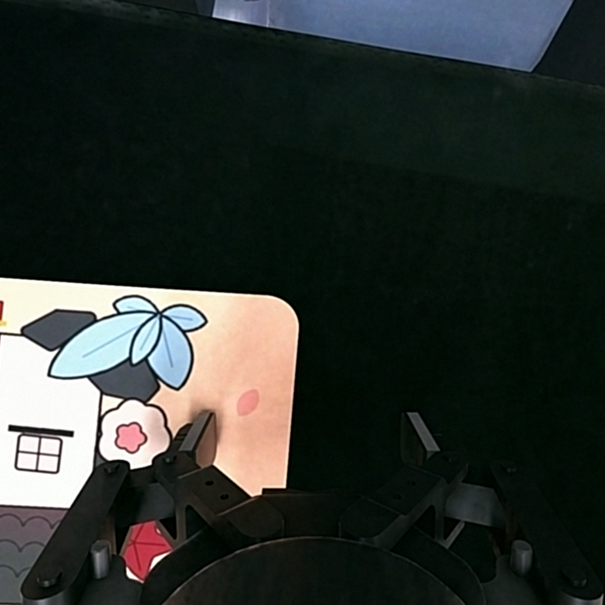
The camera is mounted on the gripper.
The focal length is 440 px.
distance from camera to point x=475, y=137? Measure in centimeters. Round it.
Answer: about 20 cm
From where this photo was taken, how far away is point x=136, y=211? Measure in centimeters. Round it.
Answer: about 19 cm
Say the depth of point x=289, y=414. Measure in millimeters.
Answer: about 212 mm
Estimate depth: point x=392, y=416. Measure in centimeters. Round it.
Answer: about 22 cm
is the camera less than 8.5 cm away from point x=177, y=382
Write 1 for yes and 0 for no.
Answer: 0
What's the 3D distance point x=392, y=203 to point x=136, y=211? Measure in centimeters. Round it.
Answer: about 11 cm
